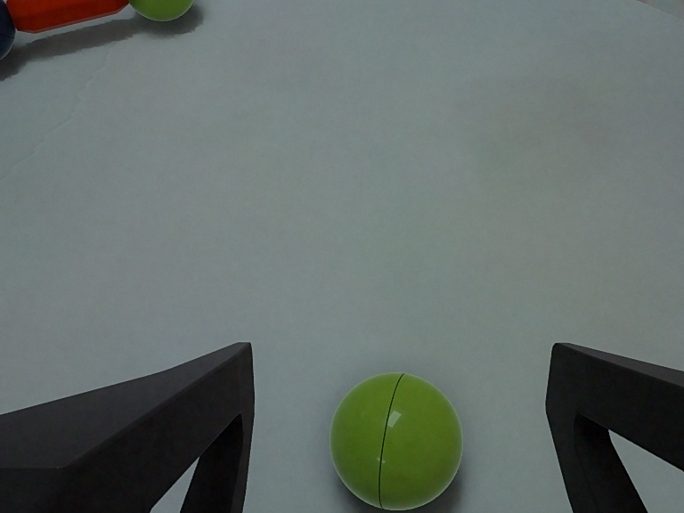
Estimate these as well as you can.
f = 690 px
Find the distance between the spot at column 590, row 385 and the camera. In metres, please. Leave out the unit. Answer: 0.104
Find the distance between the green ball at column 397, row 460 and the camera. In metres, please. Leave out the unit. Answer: 0.162
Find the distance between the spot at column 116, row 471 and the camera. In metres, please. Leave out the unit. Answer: 0.057
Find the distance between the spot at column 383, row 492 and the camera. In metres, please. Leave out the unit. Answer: 0.165
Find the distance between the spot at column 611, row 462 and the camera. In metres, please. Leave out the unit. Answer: 0.108
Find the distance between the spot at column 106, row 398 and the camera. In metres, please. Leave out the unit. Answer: 0.072
